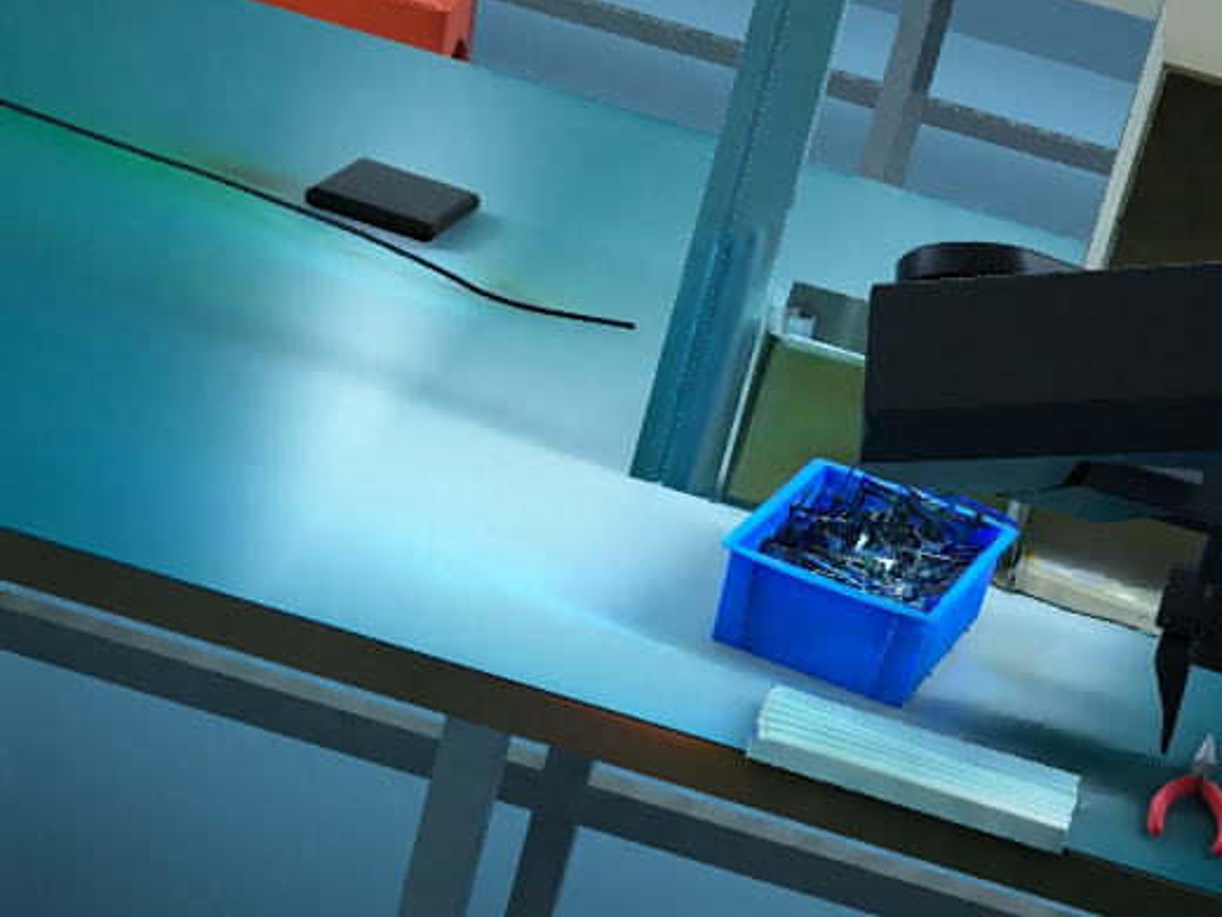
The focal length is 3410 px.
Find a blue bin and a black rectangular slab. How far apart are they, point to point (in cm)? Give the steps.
Blue bin: at (776, 610), depth ≈ 195.7 cm
Black rectangular slab: at (391, 189), depth ≈ 259.5 cm
Offset across the image ≈ 40.9 cm
Depth offset = 259.5 − 195.7 = 63.8 cm
Total distance = √(offset across the image² + depth offset²) = √(40.9² + 63.8²) = 75.8 cm
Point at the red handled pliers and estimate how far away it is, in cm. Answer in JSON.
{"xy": [1183, 786], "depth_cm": 193.3}
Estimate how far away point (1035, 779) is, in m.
1.89
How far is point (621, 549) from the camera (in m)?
2.08
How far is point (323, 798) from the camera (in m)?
3.26
